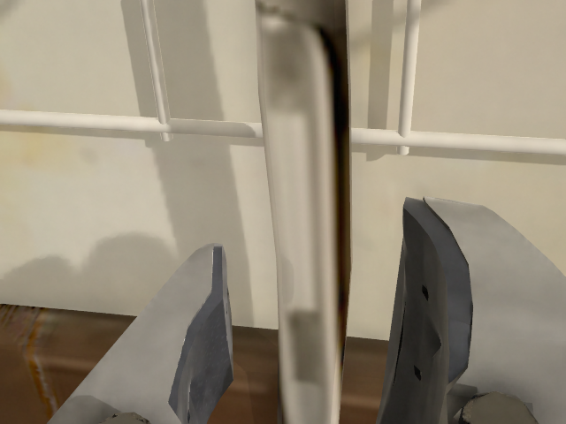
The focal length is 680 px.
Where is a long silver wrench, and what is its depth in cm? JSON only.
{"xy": [317, 131], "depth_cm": 13.3}
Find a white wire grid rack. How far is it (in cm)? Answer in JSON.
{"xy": [149, 12], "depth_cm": 15.0}
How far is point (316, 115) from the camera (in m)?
0.131
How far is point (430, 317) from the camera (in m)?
0.096
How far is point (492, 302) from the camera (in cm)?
8.0
